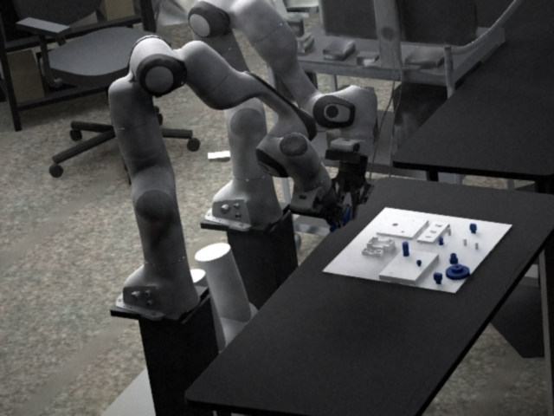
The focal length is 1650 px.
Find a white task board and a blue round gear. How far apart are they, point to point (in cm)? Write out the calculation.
White task board: pixel (426, 229), depth ≈ 450.5 cm
Blue round gear: pixel (454, 275), depth ≈ 425.3 cm
Difference in the image plane ≈ 12.5 cm
Depth difference = 450.5 - 425.3 = 25.2 cm
Total distance = √(difference in the image plane² + depth difference²) = √(12.5² + 25.2²) = 28.1 cm
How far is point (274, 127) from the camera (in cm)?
418.2
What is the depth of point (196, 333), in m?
4.305
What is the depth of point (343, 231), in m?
4.582
